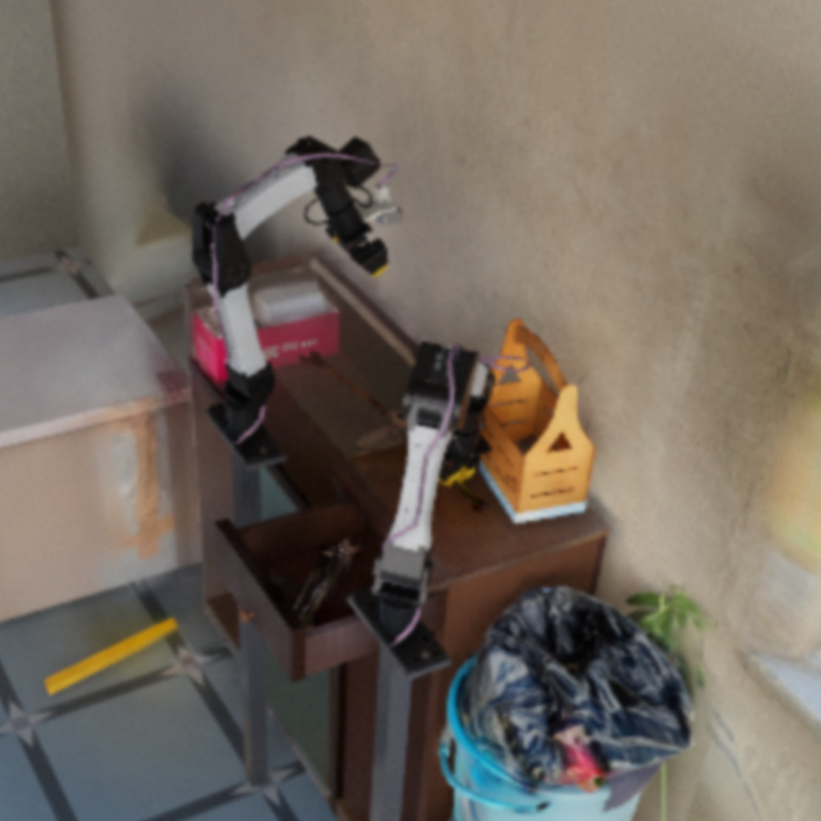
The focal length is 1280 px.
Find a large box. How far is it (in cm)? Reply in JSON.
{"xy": [26, 437], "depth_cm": 322.8}
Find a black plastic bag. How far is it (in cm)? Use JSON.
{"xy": [586, 691], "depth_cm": 211.4}
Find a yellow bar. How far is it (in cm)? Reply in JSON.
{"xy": [157, 634], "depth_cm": 352.1}
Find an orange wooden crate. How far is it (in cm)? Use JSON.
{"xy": [509, 486], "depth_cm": 231.8}
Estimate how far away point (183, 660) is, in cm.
348.7
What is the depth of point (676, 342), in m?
2.090
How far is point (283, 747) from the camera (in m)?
3.272
